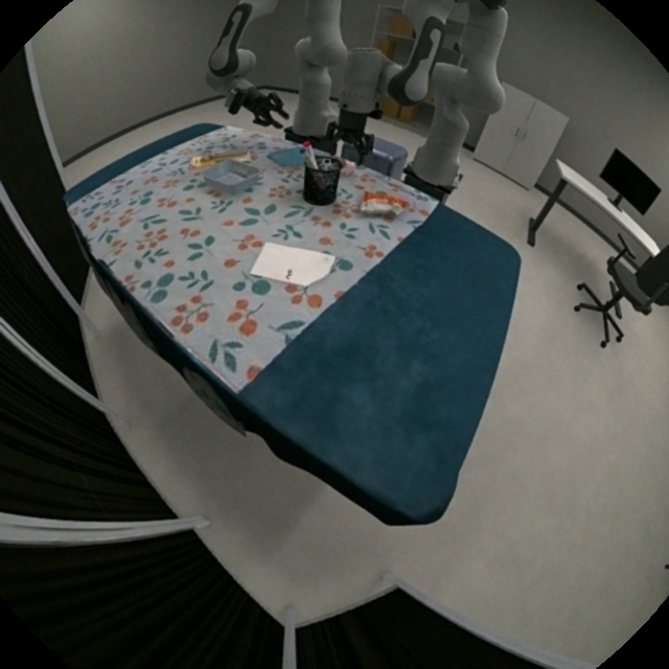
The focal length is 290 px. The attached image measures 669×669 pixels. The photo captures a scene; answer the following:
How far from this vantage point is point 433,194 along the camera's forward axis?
2.705 ft

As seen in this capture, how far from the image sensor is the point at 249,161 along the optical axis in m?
0.76

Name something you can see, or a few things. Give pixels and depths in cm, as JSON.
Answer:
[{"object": "orange snack package", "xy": [377, 200], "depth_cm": 65.2}, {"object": "blue lid", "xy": [295, 157], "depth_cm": 79.0}, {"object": "white paper card", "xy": [292, 266], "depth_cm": 52.9}, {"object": "plastic container", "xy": [227, 180], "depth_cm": 68.2}, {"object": "black mesh pen cup", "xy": [317, 198], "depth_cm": 63.5}]

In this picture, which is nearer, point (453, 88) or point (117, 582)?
point (117, 582)

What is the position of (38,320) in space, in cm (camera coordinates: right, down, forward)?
(-91.8, -4.4, 57.2)

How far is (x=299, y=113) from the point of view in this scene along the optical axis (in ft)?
2.78

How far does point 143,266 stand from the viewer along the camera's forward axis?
1.613ft

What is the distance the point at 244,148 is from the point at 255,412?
2.846 feet

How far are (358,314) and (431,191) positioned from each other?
1.957 feet

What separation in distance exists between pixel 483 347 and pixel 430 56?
2.153 ft

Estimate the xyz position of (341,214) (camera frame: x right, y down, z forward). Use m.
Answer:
(0.016, -0.279, 0.643)

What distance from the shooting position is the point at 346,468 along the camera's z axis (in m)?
0.35

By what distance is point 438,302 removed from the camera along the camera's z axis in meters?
0.53

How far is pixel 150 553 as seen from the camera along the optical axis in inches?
14.74

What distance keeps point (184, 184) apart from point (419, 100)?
0.65 metres

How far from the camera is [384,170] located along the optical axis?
89.6 centimetres

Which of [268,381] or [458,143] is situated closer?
[268,381]

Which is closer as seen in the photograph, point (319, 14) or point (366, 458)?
point (366, 458)
